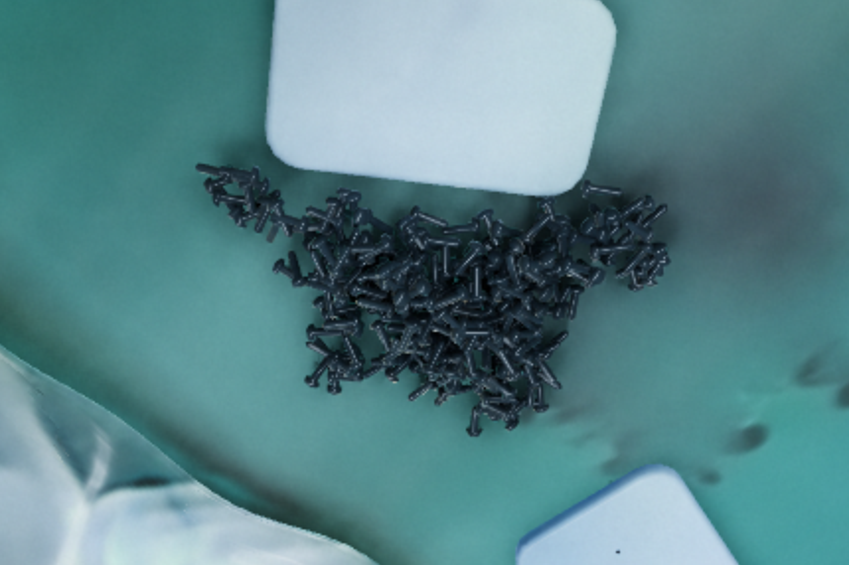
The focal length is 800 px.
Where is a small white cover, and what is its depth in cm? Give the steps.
Position in the image: (348, 12)
Edge pixels: (272, 42), (597, 114)
Apparent span = √((597 − 272)² + (114 − 42)²) = 333 px
Real span ≈ 6.8 cm
Distance from the camera = focal length × real span / apparent span = 800 × 6.8 / 333 = 16.3 cm
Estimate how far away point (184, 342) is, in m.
0.191
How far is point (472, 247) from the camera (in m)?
0.171
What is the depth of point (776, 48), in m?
0.166
